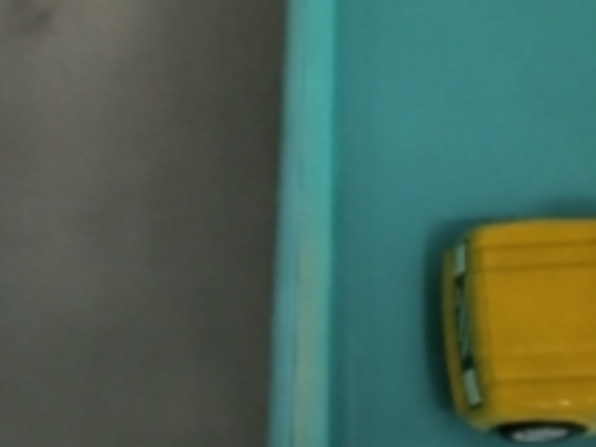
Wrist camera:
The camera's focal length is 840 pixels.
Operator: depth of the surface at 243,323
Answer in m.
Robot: Depth: 0.226 m.
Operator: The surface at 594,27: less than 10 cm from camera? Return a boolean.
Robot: False
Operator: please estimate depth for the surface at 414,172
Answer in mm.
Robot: That's 203 mm.
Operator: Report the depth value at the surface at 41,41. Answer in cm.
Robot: 26.3 cm, roughly.
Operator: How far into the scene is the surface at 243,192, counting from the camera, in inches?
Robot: Close to 9.6 in.
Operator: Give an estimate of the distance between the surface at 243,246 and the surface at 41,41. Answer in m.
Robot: I'd say 0.093 m.
